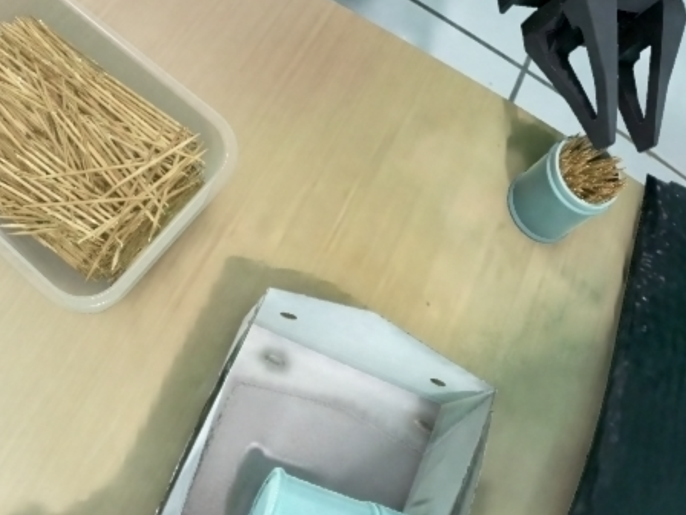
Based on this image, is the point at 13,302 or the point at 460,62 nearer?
the point at 13,302

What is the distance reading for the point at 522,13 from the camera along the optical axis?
86.6 centimetres

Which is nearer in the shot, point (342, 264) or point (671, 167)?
point (342, 264)

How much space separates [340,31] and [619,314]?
25.2 centimetres

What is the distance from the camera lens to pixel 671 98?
0.896 meters

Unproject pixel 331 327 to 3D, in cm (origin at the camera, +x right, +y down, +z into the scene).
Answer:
(-0.5, 3.3, 33.2)

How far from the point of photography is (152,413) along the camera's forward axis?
1.094ft

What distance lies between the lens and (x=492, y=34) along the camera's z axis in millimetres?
838

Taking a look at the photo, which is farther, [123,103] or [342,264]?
[342,264]

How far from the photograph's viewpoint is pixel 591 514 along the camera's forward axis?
1.154 ft

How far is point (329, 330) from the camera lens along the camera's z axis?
0.336m

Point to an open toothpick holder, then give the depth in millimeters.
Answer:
(539, 216), 401 millimeters

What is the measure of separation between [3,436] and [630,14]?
395 mm

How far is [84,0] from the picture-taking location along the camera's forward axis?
0.387m

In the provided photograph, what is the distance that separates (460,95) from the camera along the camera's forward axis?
43.9cm

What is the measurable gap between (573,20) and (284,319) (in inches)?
8.15

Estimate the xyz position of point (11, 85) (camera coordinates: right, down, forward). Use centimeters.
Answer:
(-17.8, -8.8, 34.0)
